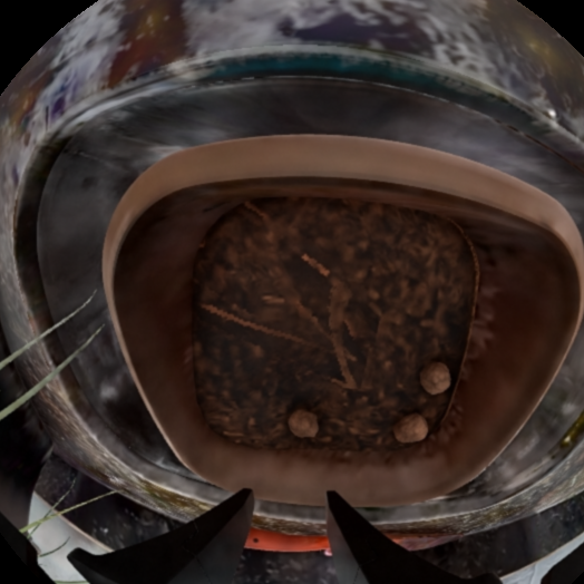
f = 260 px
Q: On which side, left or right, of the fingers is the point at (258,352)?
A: left
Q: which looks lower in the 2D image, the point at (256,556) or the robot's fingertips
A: the point at (256,556)
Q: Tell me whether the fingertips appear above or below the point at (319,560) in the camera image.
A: above
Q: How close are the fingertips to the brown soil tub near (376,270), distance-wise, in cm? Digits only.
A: 12.2
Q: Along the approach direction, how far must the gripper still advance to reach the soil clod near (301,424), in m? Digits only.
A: 0.065
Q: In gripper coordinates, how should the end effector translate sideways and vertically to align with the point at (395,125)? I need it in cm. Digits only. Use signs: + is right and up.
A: (5.3, 17.4)
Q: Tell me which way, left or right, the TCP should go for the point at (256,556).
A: left
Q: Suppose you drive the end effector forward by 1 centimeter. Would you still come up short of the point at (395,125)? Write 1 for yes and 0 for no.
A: 1
